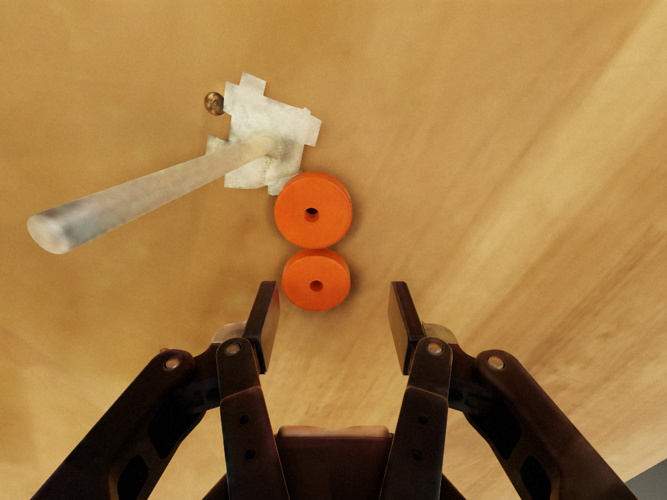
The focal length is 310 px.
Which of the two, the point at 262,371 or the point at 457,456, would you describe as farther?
the point at 457,456

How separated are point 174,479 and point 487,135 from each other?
1.222 feet

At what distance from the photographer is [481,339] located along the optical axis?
0.203 m

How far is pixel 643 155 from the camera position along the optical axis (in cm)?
14.4

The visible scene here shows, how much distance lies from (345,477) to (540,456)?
52mm

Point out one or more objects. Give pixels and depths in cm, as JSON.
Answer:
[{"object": "peg stand", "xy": [263, 123], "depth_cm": 13.0}, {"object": "orange ring", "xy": [309, 266], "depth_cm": 15.8}]

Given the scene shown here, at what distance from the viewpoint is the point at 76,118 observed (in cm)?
13.1

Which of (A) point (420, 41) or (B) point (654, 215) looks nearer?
(A) point (420, 41)

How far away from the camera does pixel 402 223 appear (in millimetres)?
159

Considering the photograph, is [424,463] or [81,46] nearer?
[424,463]

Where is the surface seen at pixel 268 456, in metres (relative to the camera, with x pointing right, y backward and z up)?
(-0.015, -0.072, -0.048)

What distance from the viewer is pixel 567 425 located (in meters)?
0.082

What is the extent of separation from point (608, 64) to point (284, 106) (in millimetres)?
133

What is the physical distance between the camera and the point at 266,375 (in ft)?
0.710

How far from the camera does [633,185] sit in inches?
5.96

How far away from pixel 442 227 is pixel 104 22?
6.55 inches

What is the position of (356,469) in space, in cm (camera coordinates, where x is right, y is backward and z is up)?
(0.6, -7.6, -5.4)

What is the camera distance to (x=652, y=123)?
0.137m
